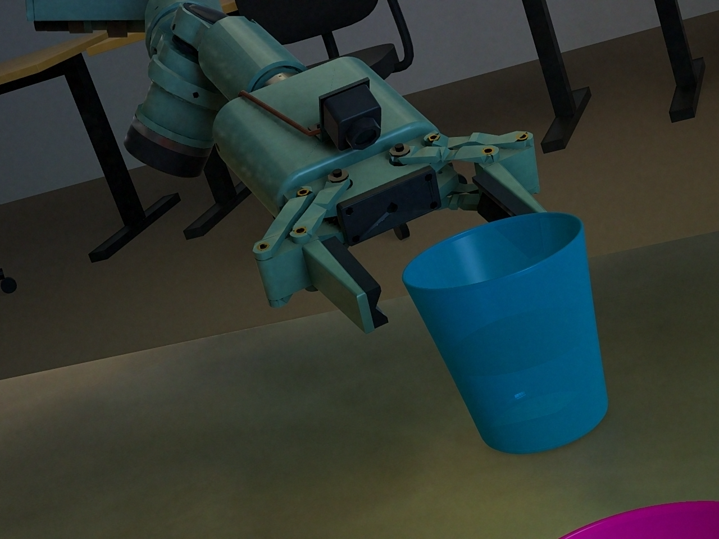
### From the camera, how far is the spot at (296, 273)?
61cm.

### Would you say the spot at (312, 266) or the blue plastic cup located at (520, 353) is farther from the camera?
The spot at (312, 266).

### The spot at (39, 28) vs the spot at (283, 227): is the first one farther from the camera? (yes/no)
Yes.

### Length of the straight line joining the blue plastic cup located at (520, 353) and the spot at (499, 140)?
16cm.

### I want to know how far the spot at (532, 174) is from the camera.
65cm.

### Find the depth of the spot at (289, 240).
61cm.

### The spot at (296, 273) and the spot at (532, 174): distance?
13cm.

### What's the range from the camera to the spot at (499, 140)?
64cm.

